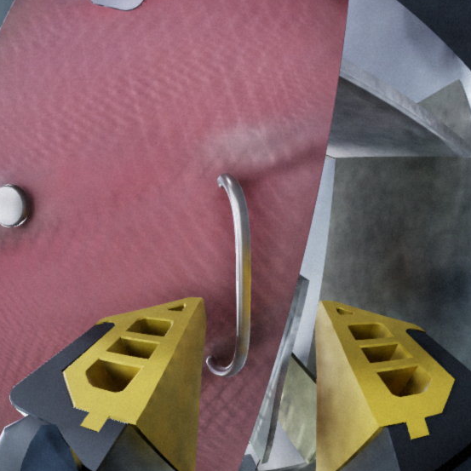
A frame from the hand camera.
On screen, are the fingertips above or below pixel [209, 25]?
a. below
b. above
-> a
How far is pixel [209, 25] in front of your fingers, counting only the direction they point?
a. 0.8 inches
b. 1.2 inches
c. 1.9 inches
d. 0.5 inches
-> c
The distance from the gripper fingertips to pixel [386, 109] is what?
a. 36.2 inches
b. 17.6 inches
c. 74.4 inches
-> b
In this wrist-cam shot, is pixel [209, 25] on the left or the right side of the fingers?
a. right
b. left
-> b
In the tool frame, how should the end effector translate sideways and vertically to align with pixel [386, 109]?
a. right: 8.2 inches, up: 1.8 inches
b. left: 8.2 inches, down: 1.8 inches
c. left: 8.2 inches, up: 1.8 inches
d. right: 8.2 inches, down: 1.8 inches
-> a
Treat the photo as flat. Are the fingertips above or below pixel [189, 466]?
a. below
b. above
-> b
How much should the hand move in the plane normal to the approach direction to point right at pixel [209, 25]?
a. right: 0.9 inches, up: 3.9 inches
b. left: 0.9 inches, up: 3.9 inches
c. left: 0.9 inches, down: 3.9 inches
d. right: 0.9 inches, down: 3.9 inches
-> b
